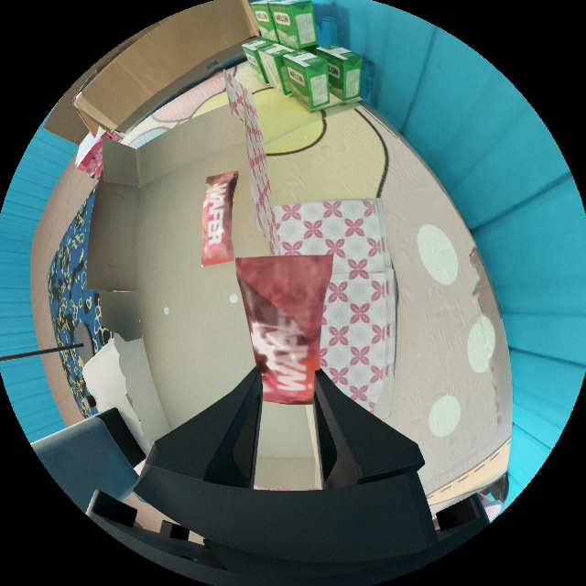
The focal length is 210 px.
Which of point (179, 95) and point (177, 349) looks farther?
point (179, 95)

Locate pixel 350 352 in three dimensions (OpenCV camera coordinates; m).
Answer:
(0.051, 0.053, 0.175)

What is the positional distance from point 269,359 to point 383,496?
0.079 meters

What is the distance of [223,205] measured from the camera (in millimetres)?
184

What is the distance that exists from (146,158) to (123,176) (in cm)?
4.9

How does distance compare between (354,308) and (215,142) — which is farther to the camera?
(215,142)

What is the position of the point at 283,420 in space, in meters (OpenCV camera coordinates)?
(-0.010, 0.127, 0.181)

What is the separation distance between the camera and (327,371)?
0.586 feet

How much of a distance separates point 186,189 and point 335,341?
0.775ft

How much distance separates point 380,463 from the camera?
0.114ft

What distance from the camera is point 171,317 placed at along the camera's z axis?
0.665 ft

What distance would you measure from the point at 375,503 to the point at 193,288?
216mm

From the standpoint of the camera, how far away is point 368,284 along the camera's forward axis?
0.173 m

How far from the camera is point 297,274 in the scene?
81 mm

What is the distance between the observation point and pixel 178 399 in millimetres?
202

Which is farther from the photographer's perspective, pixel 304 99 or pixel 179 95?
pixel 179 95

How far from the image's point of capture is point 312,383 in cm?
10.2
